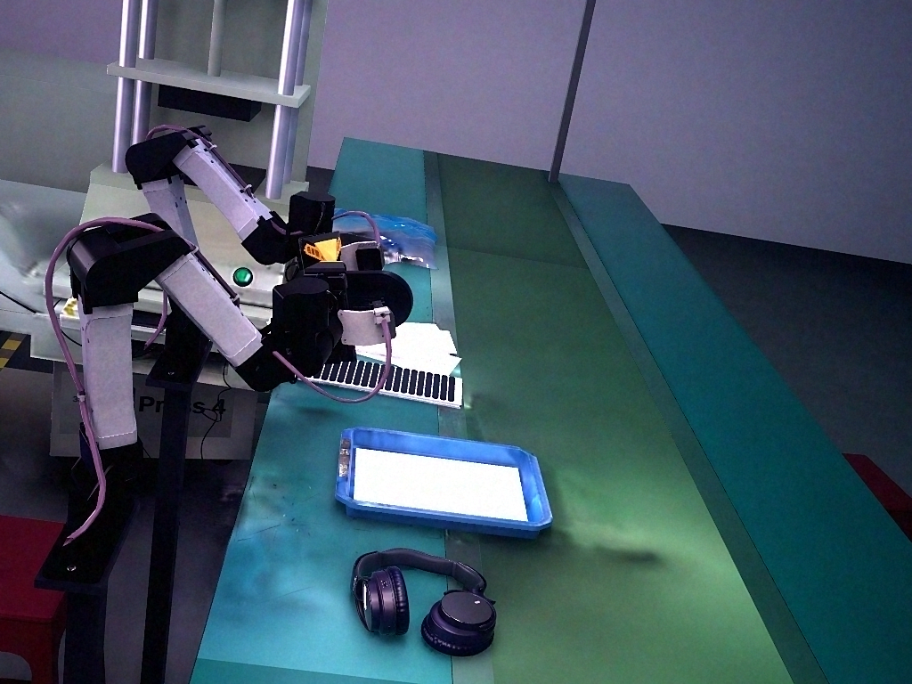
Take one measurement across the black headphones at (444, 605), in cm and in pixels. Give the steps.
Real size: about 19.0 cm
Edge pixels: (350, 581), (495, 618)
Apparent size = sqrt((495 - 350)^2 + (618 - 581)^2) = 150 px
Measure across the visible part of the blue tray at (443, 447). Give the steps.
Real size: about 32.5 cm
Edge pixels: (337, 469), (546, 495)
Apparent size = sqrt((546 - 337)^2 + (495 - 469)^2) = 211 px
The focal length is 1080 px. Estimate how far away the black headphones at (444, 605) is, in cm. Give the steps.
Distance from the camera = focal length * real size / apparent size = 1080 * 19.0 / 150 = 136.8 cm
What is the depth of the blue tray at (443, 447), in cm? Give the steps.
Distance from the camera = focal length * real size / apparent size = 1080 * 32.5 / 211 = 166.4 cm
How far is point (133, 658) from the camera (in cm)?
232.1
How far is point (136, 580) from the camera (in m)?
2.574
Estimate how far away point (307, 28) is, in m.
2.792
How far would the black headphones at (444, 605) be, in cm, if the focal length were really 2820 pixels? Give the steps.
Distance from the camera = focal length * real size / apparent size = 2820 * 19.0 / 150 = 357.2 cm
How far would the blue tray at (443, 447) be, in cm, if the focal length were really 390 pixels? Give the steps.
Distance from the camera = focal length * real size / apparent size = 390 * 32.5 / 211 = 60.1 cm
